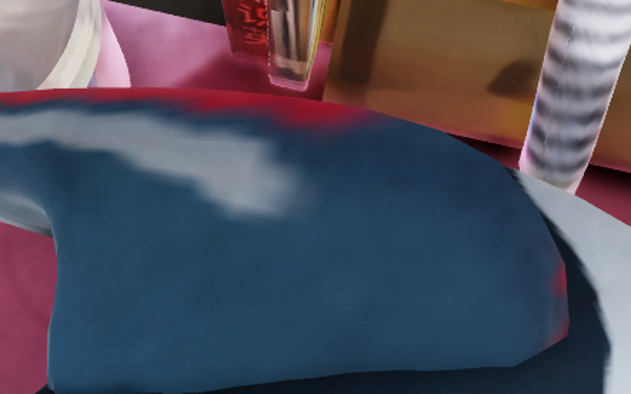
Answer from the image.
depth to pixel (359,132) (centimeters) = 11
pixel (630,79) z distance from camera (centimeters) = 20
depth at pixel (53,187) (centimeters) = 12
